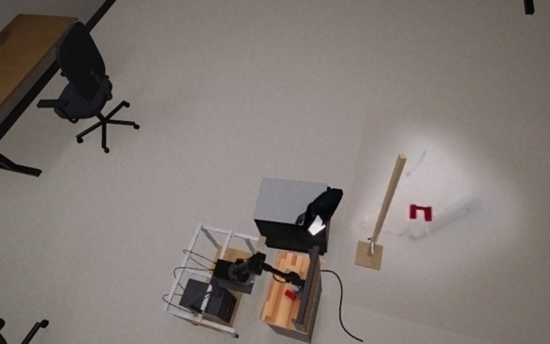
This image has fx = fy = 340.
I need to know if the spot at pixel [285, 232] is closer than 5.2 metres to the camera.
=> yep
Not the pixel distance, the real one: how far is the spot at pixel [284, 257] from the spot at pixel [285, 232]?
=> 0.28 metres
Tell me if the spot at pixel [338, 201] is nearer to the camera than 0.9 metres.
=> nope
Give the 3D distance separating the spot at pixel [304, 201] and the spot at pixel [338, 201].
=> 0.22 metres
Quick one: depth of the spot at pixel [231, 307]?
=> 2.17 metres
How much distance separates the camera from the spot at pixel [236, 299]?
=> 2.26 metres
